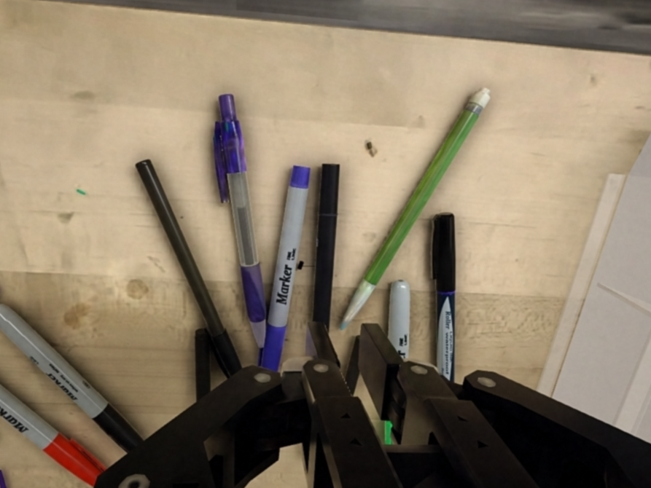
How far is the purple writing instrument located at (x=232, y=154) to the green pen located at (x=469, y=113), in cm?
12.3
What depth would a depth sensor at the camera report for the long black pen located at (x=324, y=220), in cm?
21.5
For this image, is the purple writing instrument located at (x=232, y=154) less than 50 cm away from the camera? Yes or no?
yes
How far is the light grey marker located at (x=10, y=324) from where the picture was taken, in cm?
19.8
Does the point at (x=397, y=10) appear closer to the camera than the green pen located at (x=469, y=113) in this picture? Yes or no?
no
Check if the point at (x=554, y=17) is closer to camera than the point at (x=539, y=344). Yes or no?
no
how much behind the point at (x=289, y=376) is the point at (x=368, y=56)
I need it in cm.
8.4
camera to the point at (x=458, y=441) longer than camera to the point at (x=116, y=231)? Yes or no?
no
